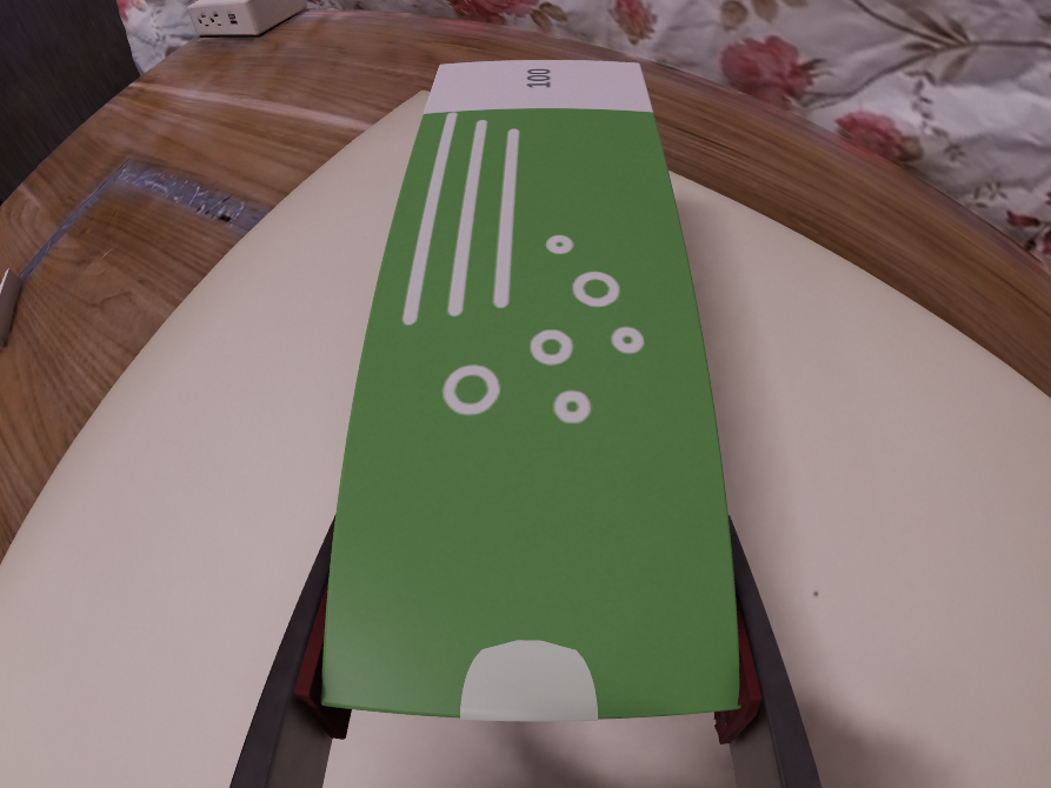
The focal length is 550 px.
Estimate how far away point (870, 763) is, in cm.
14.3
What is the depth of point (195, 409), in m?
0.20
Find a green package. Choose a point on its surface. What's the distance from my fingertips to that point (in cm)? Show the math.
Where the fingertips would meet: pixel (531, 554), depth ≈ 12.0 cm
Green package: pixel (493, 353), depth ≈ 11.1 cm
Ahead = object depth - fingertip depth = 11.1 - 12.0 = -0.9 cm
Right of the fingertips ≈ -0.7 cm
Down from the fingertips ≈ -4.3 cm
Total distance = sqrt(ahead^2 + right^2 + down^2) = sqrt((-0.9)^2 + (-0.7)^2 + (-4.3)^2) = 4.4 cm
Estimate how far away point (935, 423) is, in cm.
19.3
